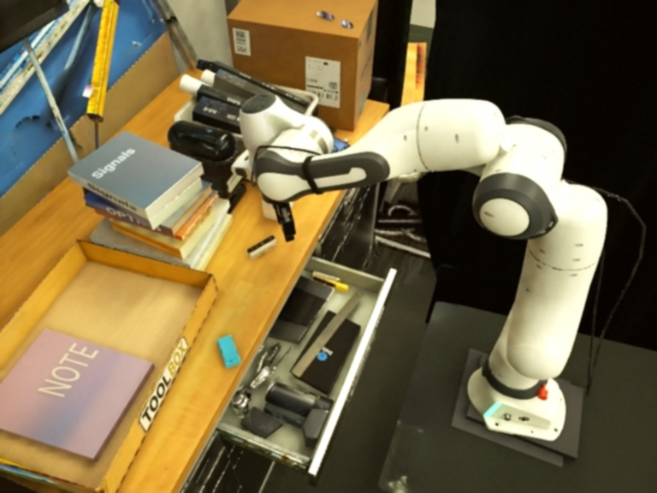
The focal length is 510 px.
Prompt: What distance is the dark grey ruler at 327,336 from the camera at?
Response: It's roughly 126.7 centimetres from the lens.

Prompt: What distance is point 46,349 from the camera at?
Response: It's roughly 107.2 centimetres from the lens.

Prompt: What distance is the book at 179,218 from the camera at?
Response: It's roughly 111.6 centimetres from the lens.

